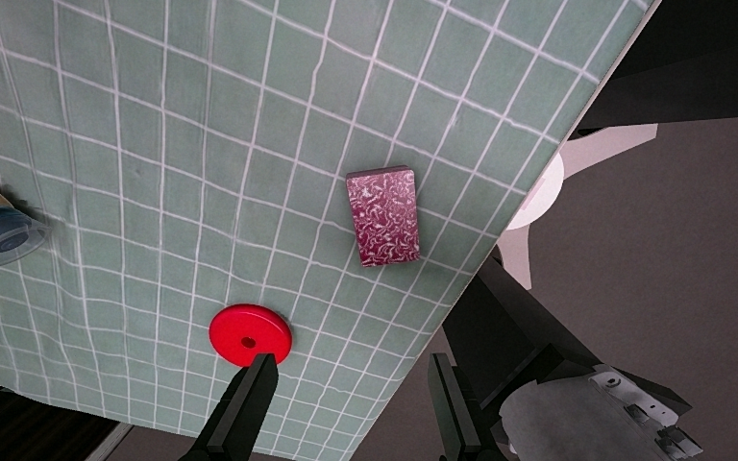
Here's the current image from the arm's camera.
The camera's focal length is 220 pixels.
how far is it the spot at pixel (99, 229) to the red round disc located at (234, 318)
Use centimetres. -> Around 16.3 cm
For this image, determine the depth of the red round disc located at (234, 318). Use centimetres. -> Around 24.9 cm
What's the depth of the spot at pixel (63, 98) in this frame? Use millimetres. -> Around 181 mm
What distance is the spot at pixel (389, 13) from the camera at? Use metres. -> Around 0.161 m
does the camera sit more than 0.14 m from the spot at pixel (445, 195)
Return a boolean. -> True
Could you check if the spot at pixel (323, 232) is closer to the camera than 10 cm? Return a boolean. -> False
